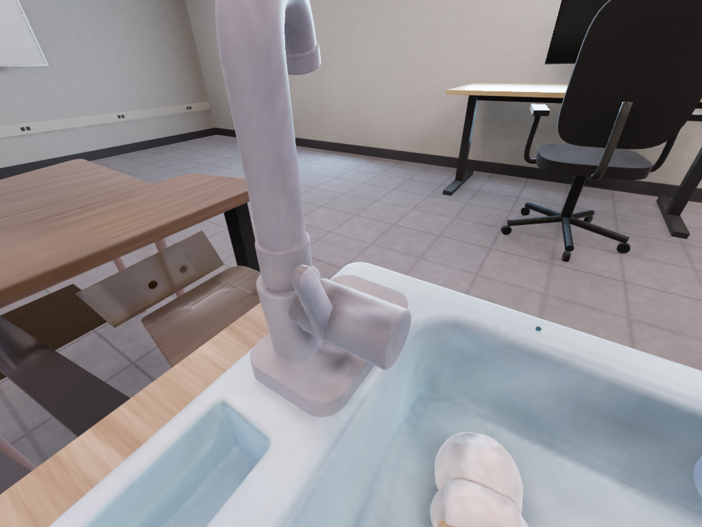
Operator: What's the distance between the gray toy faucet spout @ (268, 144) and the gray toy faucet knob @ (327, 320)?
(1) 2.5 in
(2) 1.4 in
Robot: 1
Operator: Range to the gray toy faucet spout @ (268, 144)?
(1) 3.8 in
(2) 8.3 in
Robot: 1
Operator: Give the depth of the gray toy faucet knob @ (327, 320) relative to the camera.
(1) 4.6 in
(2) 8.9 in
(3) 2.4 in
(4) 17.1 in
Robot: 1
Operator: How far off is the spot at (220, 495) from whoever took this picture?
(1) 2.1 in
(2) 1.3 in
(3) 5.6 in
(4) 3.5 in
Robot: 3
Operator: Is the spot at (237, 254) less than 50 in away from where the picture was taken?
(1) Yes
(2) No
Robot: 1
